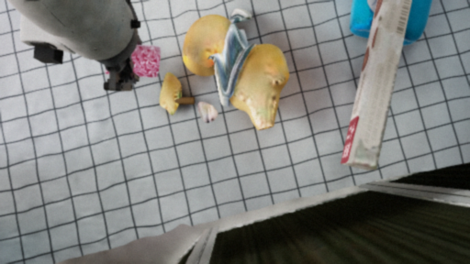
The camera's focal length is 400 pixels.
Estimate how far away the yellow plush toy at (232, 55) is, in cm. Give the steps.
Real span ≈ 18.5 cm
Edges: (198, 19), (278, 103)
Span in the image = sqrt((278 - 198)^2 + (103 - 19)^2) = 116 px
Distance = focal length * real span / span in the image = 400 * 18.5 / 116 = 63.8 cm
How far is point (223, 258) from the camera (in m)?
0.823
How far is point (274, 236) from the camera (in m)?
0.902
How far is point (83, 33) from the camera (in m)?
0.400
